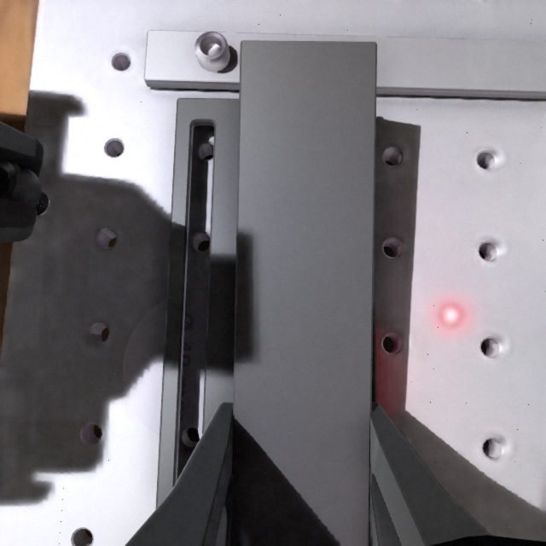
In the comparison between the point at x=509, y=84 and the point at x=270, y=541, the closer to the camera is the point at x=270, y=541.
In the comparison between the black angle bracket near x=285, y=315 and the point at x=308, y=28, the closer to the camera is the black angle bracket near x=285, y=315.
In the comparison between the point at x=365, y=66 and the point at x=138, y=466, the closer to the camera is the point at x=365, y=66.
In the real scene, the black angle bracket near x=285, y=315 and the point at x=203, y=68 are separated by 7.5 cm, point to point.
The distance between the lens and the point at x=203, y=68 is 15.5 cm.
